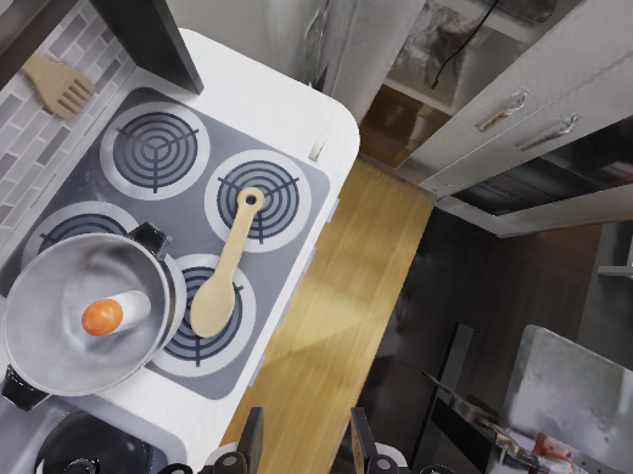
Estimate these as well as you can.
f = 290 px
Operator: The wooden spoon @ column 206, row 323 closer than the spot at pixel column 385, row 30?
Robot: yes
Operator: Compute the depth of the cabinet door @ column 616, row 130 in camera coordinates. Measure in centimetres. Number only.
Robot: 54.9
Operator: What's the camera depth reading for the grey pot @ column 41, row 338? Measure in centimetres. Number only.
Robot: 26.0
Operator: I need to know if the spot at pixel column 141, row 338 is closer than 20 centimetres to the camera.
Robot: no
